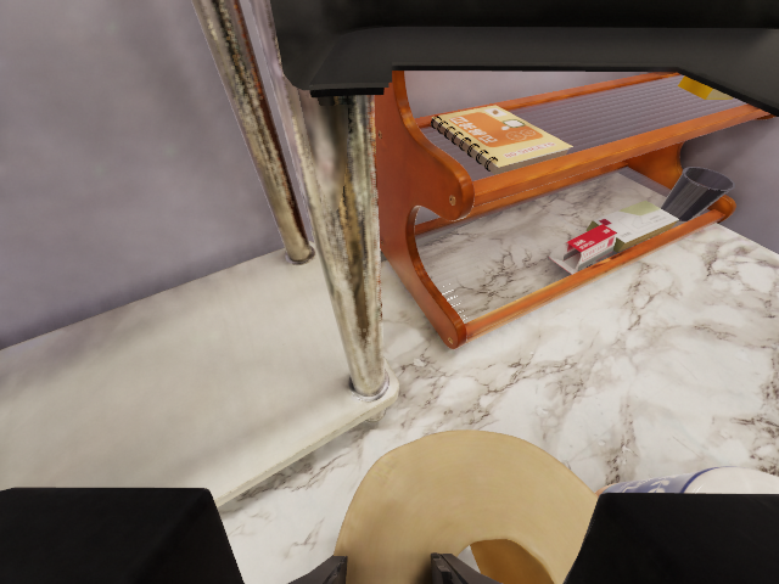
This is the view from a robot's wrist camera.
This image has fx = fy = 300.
The gap between the jaw tips and the spiral notebook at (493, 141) is about 28.3 cm.
